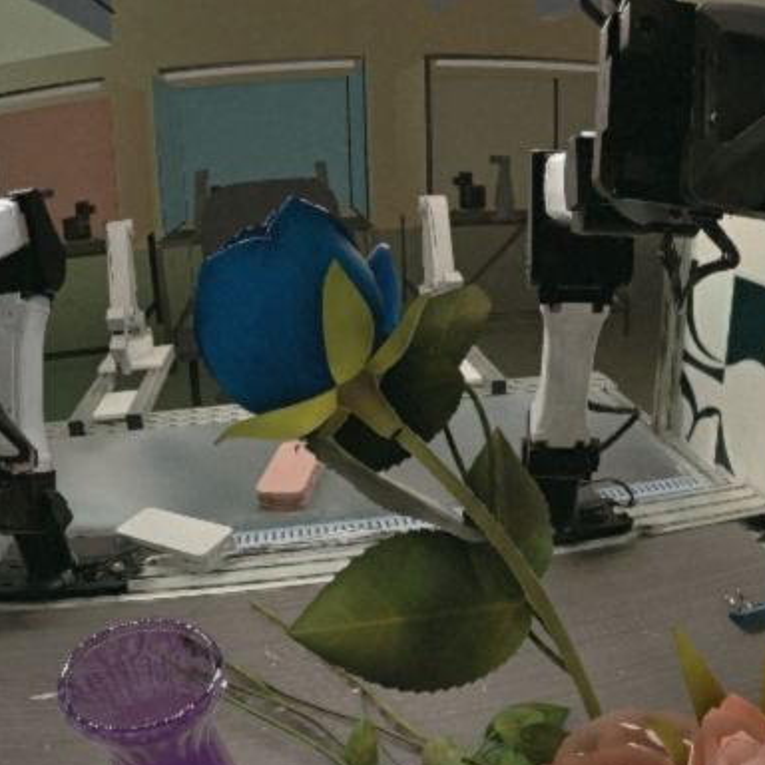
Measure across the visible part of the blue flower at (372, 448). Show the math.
Actual span ≈ 13.1 cm
Edges: (302, 199), (441, 689)
Apparent span = √((441 − 302)² + (689 − 199)²) = 509 px
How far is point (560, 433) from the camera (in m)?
0.76
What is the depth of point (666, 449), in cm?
109.5
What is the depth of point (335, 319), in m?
0.16
